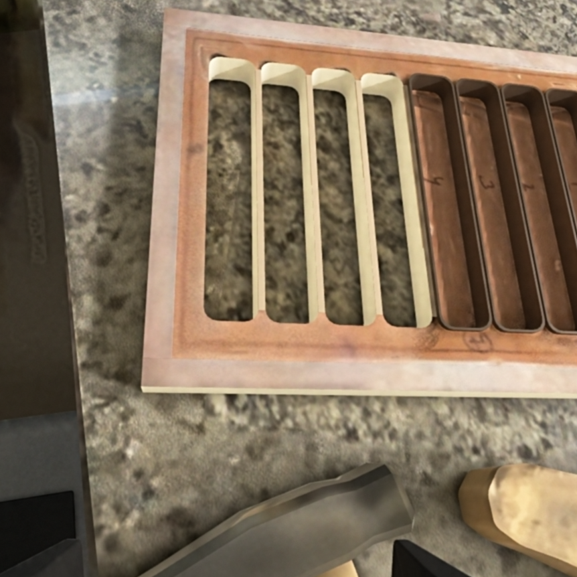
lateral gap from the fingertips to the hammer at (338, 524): right: 0.032 metres
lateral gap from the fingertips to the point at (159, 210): left: 0.035 metres
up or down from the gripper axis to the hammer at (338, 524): down
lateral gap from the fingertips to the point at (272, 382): right: 0.010 metres
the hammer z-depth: 0.173 metres
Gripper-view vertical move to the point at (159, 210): up
